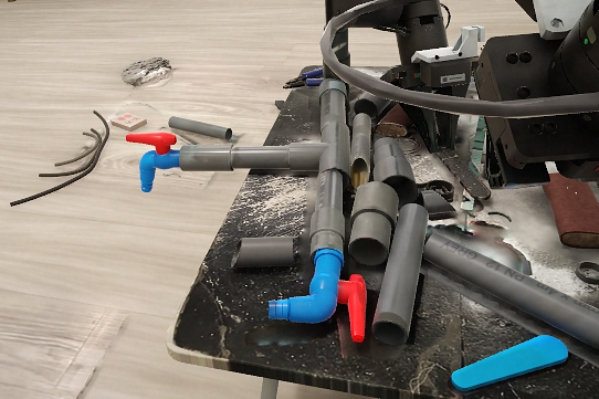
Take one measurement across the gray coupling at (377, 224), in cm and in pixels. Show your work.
Real size ~ 4.1 cm
Endpoints: (350, 221), (395, 226)
Apparent size = sqrt((395 - 350)**2 + (226 - 221)**2) = 45 px
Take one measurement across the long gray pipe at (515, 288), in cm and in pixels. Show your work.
Real size ~ 2.5 cm
Endpoints: (509, 302), (523, 274)
Apparent size = sqrt((523 - 509)**2 + (302 - 274)**2) = 31 px
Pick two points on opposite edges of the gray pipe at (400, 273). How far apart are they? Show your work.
Real size ~ 2.7 cm
Endpoints: (385, 271), (418, 277)
Apparent size = sqrt((418 - 385)**2 + (277 - 271)**2) = 34 px
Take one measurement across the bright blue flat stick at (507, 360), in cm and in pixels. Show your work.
Real size ~ 2.0 cm
Endpoints: (505, 350), (512, 376)
Apparent size = sqrt((512 - 505)**2 + (376 - 350)**2) = 27 px
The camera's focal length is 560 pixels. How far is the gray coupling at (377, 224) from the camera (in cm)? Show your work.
Distance = focal length * real size / apparent size = 560 * 4.1 / 45 = 51.0 cm
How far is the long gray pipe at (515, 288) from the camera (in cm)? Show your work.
Distance = focal length * real size / apparent size = 560 * 2.5 / 31 = 45.2 cm
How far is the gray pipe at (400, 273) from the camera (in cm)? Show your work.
Distance = focal length * real size / apparent size = 560 * 2.7 / 34 = 44.5 cm
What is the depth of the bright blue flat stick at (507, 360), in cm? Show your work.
Distance = focal length * real size / apparent size = 560 * 2.0 / 27 = 41.5 cm
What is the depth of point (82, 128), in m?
1.418
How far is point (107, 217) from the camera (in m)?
1.066
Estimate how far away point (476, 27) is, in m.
0.577
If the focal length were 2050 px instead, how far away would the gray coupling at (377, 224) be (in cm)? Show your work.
Distance = focal length * real size / apparent size = 2050 * 4.1 / 45 = 186.8 cm
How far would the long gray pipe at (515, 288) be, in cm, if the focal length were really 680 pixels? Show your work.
Distance = focal length * real size / apparent size = 680 * 2.5 / 31 = 54.8 cm
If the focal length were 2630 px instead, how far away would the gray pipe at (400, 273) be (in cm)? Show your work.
Distance = focal length * real size / apparent size = 2630 * 2.7 / 34 = 208.9 cm
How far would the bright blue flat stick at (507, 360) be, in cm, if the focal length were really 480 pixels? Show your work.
Distance = focal length * real size / apparent size = 480 * 2.0 / 27 = 35.6 cm
